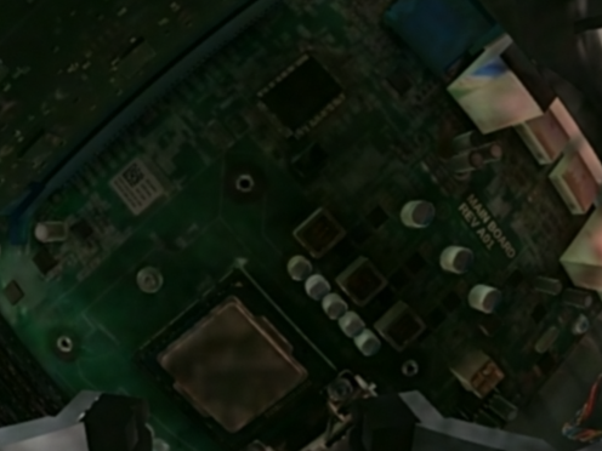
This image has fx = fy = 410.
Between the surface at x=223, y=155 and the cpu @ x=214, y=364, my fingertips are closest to the cpu @ x=214, y=364.
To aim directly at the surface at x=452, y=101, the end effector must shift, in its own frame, up.
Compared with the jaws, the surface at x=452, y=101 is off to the right.
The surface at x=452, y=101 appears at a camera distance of 118 millimeters.
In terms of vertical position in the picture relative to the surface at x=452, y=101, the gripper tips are further down.
